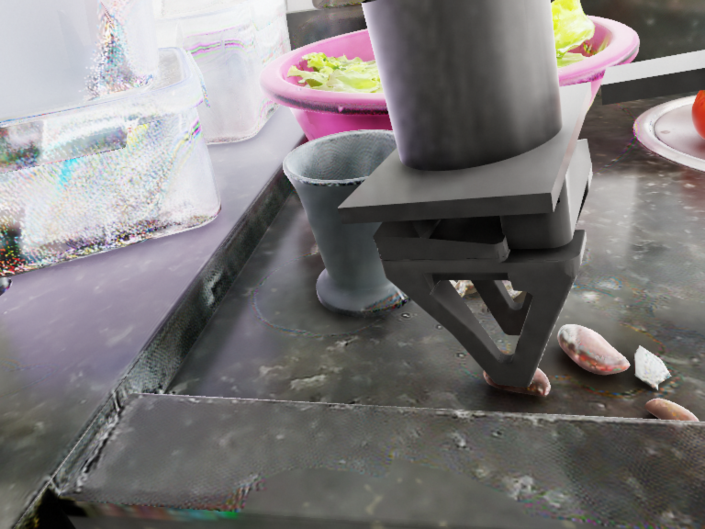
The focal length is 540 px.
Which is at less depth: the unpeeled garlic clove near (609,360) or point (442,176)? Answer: point (442,176)
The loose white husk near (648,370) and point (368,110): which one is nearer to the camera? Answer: loose white husk near (648,370)
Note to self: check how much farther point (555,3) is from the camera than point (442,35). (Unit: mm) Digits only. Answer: 319
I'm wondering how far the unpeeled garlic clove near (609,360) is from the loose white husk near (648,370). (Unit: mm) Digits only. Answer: 19
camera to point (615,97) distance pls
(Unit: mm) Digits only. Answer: 157
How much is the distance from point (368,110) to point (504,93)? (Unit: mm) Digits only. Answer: 204
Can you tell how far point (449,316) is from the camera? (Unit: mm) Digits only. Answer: 204
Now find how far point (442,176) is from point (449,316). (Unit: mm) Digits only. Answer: 59
